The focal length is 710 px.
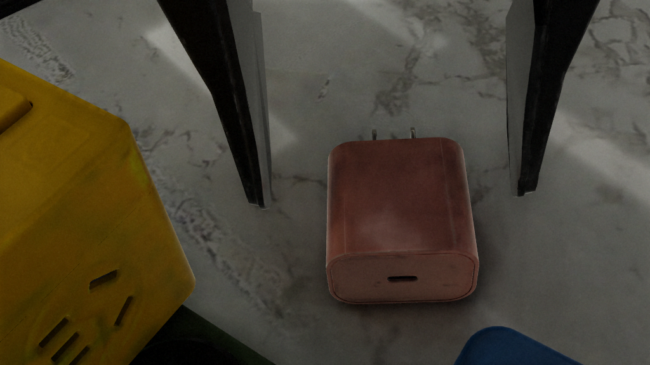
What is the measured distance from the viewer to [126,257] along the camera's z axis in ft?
0.51

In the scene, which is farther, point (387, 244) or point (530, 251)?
point (530, 251)

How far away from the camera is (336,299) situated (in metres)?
0.22

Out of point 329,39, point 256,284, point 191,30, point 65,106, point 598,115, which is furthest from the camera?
point 329,39

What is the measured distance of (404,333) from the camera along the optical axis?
20.7cm

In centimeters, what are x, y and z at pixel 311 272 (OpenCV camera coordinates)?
(-0.4, 2.8, 22.3)

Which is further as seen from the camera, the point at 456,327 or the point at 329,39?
the point at 329,39

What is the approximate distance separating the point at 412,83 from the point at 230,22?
4.48 inches

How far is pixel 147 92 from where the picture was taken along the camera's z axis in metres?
0.28

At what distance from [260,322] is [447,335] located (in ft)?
0.18

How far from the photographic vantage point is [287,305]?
216mm

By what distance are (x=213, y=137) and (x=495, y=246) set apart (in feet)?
0.36

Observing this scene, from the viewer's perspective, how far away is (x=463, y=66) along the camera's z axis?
0.28m

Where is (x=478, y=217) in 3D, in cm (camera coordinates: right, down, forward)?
(5.0, 1.1, 23.1)

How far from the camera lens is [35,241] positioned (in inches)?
5.12

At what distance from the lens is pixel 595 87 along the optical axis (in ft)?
0.86

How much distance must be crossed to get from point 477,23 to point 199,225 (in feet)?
0.47

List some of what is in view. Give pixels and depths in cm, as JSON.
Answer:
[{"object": "pink plug", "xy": [386, 212], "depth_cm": 20.1}]
